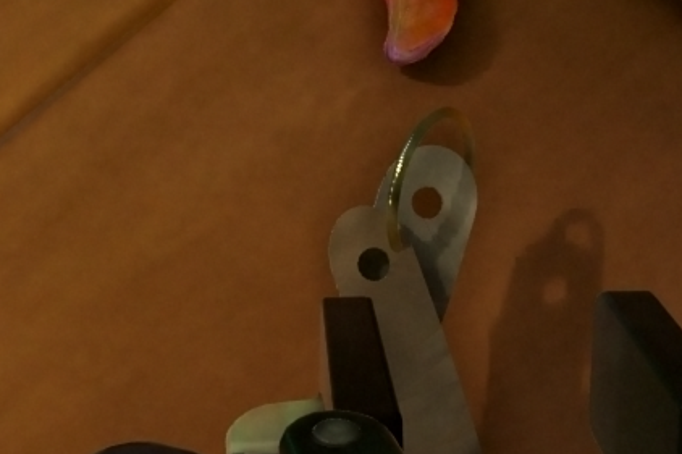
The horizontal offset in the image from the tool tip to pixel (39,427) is 72 millimetres left.
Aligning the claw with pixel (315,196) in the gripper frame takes 19 millimetres left and 1 millimetre up.
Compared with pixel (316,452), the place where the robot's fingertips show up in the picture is higher.
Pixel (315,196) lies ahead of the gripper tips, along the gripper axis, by 69 millimetres.
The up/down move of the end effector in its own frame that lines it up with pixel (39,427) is 39 millimetres down.
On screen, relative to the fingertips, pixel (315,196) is higher.
